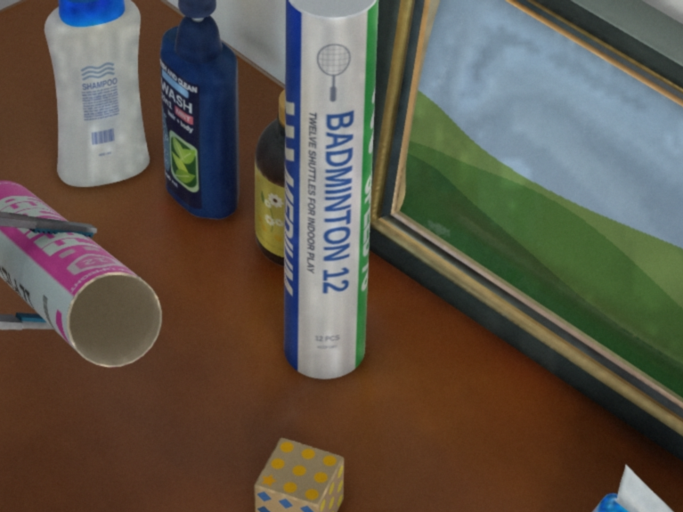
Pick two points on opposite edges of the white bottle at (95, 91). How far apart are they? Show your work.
True size ≈ 7.2 cm
Opposite edges: (56, 94), (138, 89)
Size in pixels = √((138 − 56)² + (94 − 89)²) = 82 px
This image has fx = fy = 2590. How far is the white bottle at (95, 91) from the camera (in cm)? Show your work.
Distance = focal length × true size / size in pixels = 2590 × 7.2 / 82 = 227.4 cm
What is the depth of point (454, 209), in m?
2.196
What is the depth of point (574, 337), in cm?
215.3
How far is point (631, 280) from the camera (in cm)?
207.9
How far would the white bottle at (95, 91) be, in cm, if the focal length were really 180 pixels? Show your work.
Distance = focal length × true size / size in pixels = 180 × 7.2 / 82 = 15.8 cm
